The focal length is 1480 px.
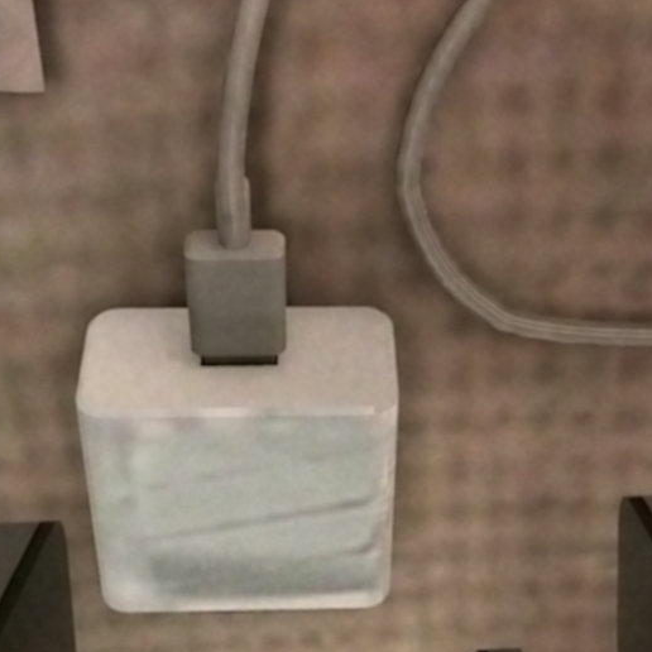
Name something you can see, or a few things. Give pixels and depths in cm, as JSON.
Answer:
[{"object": "cable plug", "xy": [220, 326], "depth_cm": 23.9}, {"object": "white charger block", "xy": [243, 495], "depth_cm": 25.0}]

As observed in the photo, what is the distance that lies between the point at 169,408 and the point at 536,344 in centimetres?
6.9

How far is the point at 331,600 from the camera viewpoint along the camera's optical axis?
26.7cm

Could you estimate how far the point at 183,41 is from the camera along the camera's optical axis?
225 mm

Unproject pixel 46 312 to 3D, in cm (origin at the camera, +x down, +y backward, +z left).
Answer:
(-0.2, -25.8, 4.8)

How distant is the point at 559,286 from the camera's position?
0.841 ft

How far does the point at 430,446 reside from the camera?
281 millimetres

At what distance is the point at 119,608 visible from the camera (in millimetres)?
268

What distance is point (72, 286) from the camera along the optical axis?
255 mm

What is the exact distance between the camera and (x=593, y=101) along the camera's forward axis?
9.17 inches

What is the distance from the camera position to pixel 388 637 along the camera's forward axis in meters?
0.316

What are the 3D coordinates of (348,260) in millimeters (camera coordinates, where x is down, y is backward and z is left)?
(-11, -252, -4)

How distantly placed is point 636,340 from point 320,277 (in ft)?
0.187
